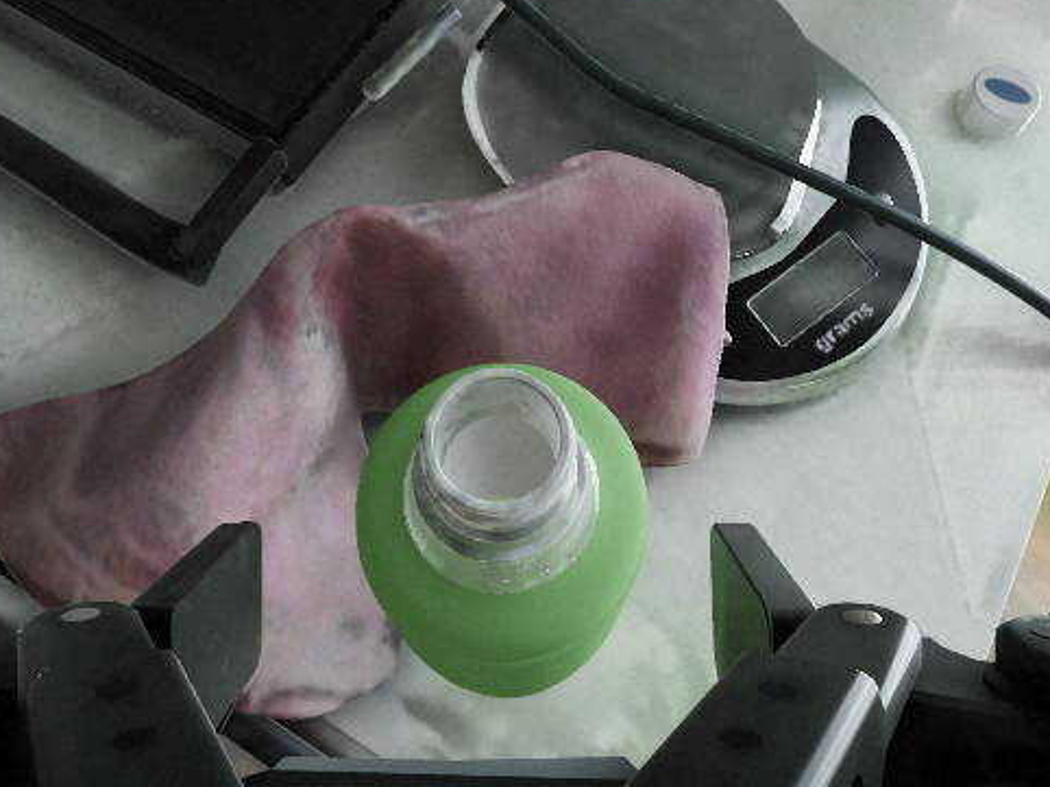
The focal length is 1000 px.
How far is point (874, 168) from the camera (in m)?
0.40
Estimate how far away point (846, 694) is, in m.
0.08
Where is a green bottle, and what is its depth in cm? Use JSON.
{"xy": [554, 485], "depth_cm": 16.8}
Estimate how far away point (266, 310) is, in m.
0.31
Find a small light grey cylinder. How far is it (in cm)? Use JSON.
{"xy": [992, 110], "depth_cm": 42.6}
